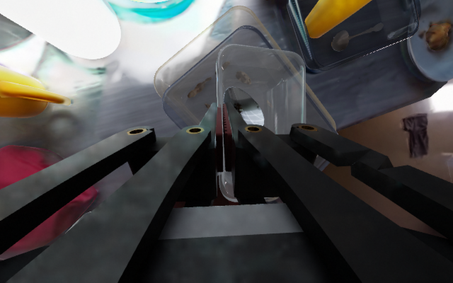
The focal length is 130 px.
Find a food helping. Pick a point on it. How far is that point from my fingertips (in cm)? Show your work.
Where the fingertips would meet: pixel (221, 115), depth ≈ 12.2 cm
Food helping: pixel (437, 43), depth ≈ 35.0 cm
Forward = object depth − fingertip depth = 35.0 − 12.2 = 22.8 cm
Right of the fingertips ≈ 56.3 cm
Down from the fingertips ≈ -23.6 cm
Straight-line distance = √(forward² + right² + down²) = √(22.8² + 56.3² + (-23.6)²) = 65.2 cm
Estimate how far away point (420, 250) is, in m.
0.01
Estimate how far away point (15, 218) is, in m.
0.02
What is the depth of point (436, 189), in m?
0.02
